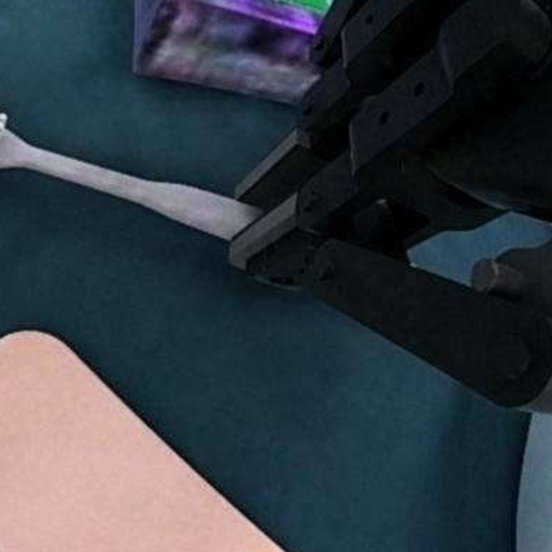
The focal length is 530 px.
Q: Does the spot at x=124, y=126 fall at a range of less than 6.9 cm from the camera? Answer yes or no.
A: No.
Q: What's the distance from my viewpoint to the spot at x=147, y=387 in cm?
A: About 13.6 cm.
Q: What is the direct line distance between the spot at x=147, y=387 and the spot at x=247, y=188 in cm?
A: About 6.2 cm.
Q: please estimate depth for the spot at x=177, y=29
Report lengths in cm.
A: About 15.2 cm.
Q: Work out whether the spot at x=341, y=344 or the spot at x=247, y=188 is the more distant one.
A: The spot at x=341, y=344.
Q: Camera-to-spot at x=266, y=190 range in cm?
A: About 14.5 cm.
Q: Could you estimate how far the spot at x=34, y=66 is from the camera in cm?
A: About 14.9 cm.
